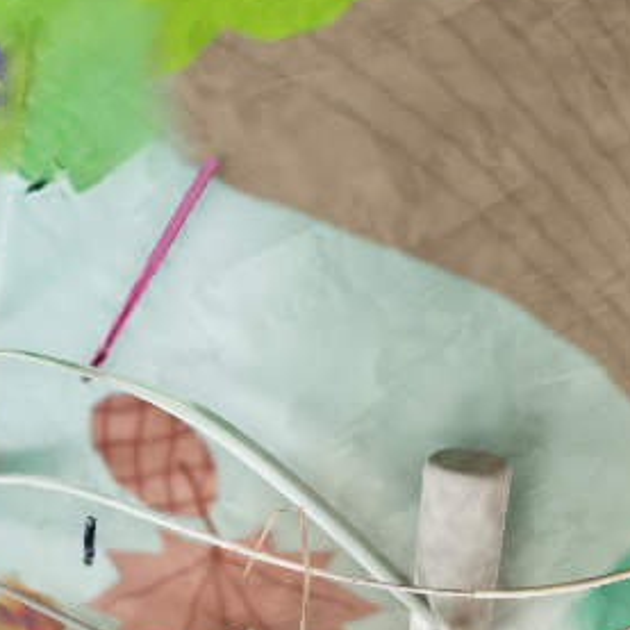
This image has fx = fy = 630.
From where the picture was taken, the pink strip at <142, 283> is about 18.7 cm away.
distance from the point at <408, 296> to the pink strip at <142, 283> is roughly 8.0 cm
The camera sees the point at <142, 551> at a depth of 19.3 cm.
